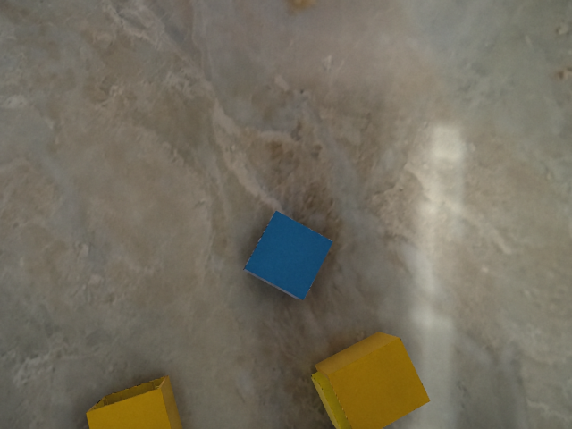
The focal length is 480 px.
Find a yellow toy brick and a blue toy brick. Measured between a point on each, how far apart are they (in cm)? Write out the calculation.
Yellow toy brick: at (385, 383), depth ≈ 22.0 cm
Blue toy brick: at (296, 265), depth ≈ 23.1 cm
Offset across the image ≈ 6.7 cm
Depth offset = 23.1 - 22.0 = 1.1 cm
Distance = √(offset across the image² + depth offset²) = √(6.7² + 1.1²) = 6.8 cm
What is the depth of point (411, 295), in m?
0.26
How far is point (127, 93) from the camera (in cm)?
25.8
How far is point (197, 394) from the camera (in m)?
0.24
